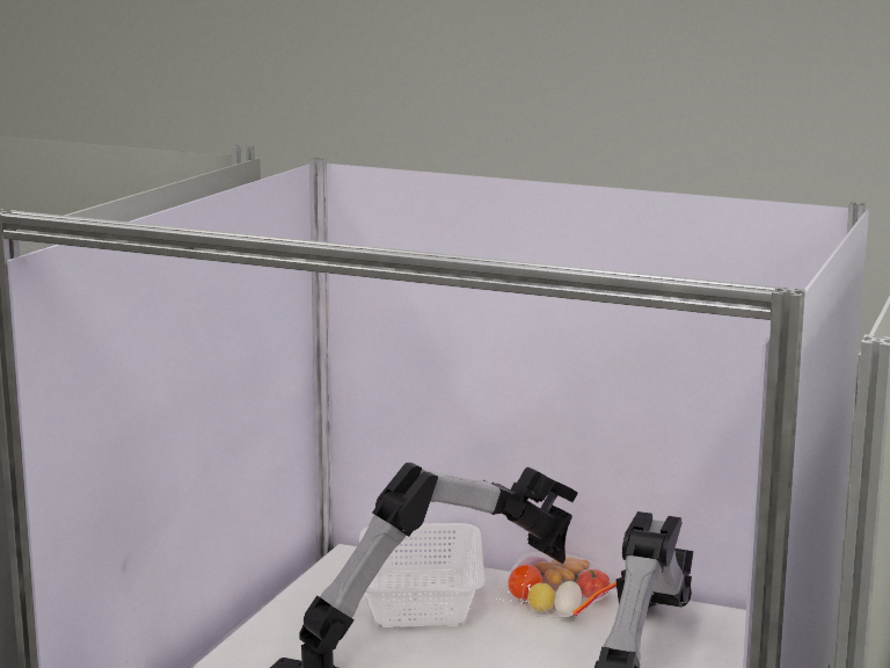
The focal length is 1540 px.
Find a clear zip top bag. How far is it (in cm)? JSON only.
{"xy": [539, 585], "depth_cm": 336.8}
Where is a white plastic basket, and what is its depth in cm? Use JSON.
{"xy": [380, 601], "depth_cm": 324.8}
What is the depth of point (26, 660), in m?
2.73
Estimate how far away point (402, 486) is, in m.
3.10
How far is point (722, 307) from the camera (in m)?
2.16
